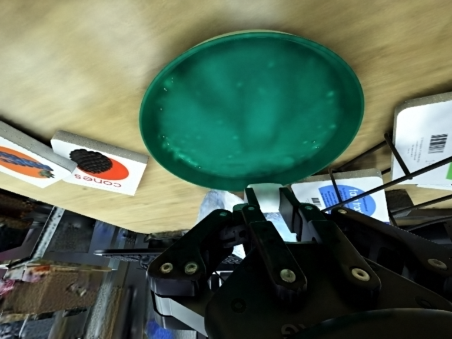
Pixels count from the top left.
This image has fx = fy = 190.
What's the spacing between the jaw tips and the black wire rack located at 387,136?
133 mm
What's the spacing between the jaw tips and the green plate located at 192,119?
95 mm
